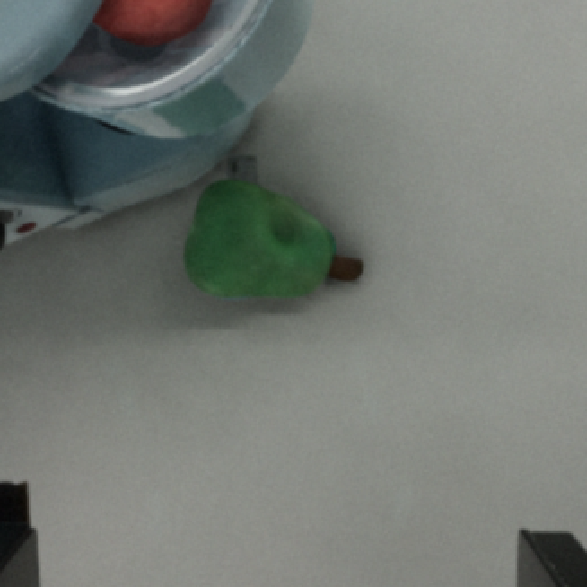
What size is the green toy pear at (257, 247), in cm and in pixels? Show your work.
Physical size ≈ 9.4 cm
Opposite edges: (192, 226), (353, 279)
Apparent size = √((353 − 192)² + (279 − 226)²) = 169 px
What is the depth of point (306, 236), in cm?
36.8
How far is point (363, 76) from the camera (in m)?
0.397
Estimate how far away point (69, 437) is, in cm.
43.1
